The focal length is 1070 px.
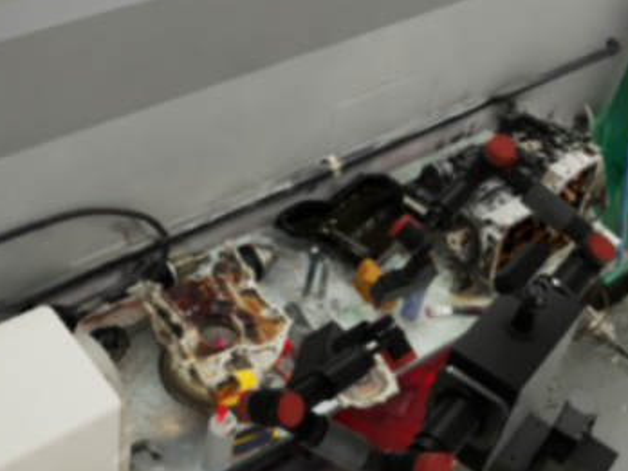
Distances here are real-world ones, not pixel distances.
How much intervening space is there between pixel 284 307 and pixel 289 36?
696 millimetres

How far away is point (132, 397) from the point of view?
8.312 feet

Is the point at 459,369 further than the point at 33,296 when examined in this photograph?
No

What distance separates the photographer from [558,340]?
2.142 m

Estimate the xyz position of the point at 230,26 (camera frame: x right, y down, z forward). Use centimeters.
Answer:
(-18.9, -47.1, 241.2)

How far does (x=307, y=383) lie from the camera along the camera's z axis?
6.031ft

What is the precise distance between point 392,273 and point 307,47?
619mm

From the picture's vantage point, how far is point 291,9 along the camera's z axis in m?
2.509

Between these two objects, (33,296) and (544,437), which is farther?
(33,296)

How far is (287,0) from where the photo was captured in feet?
8.136

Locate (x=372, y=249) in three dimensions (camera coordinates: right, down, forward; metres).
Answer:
(0.160, 0.039, 2.917)

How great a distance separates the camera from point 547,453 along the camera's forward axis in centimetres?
219.4

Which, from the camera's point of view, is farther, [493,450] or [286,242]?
[286,242]

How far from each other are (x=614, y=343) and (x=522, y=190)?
183.3 centimetres

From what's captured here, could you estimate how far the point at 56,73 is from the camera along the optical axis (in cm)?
217.7

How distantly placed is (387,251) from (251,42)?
781mm

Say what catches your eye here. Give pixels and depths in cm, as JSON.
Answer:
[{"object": "grey bottle", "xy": [221, 446], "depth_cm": 233.2}, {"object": "white box", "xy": [2, 387], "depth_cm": 214.6}, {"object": "wall pipe", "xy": [231, 210], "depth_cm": 279.3}, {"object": "stained metal housing", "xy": [248, 302], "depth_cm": 262.8}]

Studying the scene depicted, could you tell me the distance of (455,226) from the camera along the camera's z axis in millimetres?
2913
